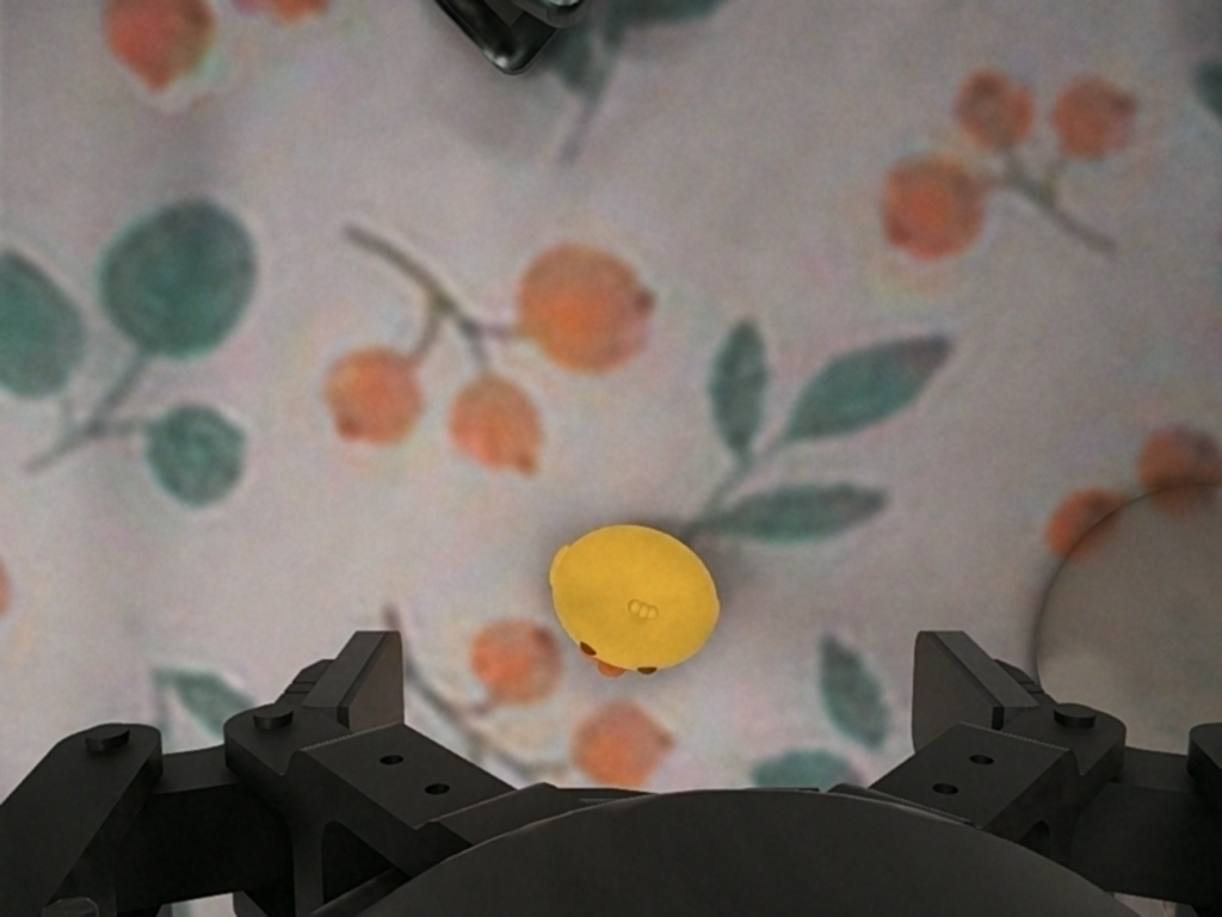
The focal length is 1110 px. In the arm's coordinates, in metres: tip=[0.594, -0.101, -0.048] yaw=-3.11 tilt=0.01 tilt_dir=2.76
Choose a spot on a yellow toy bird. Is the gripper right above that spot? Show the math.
Yellow toy bird: at (627, 588)
Where the gripper would land: (647, 617)
Gap right in the image ~ -0.004 m
Gap up in the image ~ 0.005 m
Image right, in the arm's axes = (cos(yaw), sin(yaw)) = (cos(-3.11), sin(-3.11)) = (-1.000, -0.032)
Image up, in the arm's axes = (-sin(yaw), cos(yaw)) = (0.032, -1.000)
Move = gap right * image right + gap up * image up = -0.004 * (-1.000, -0.032) + 0.005 * (0.032, -1.000) = (0.004, -0.005) m
New position = tip + move = (0.594, -0.101) + (0.004, -0.005) = (0.598, -0.106) m
Length of the move = sqrt(0.004**2 + (-0.005)**2) = 0.006 m
Lined up (within 0.02 m)? 0.006 < 0.02, so yes
